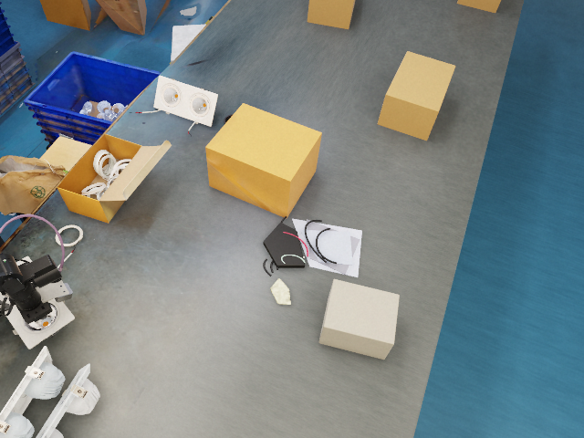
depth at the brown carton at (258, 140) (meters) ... 1.64
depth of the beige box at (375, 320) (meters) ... 1.35
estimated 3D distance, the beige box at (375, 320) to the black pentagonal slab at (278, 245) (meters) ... 0.42
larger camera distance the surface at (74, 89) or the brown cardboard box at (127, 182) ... surface at (74, 89)
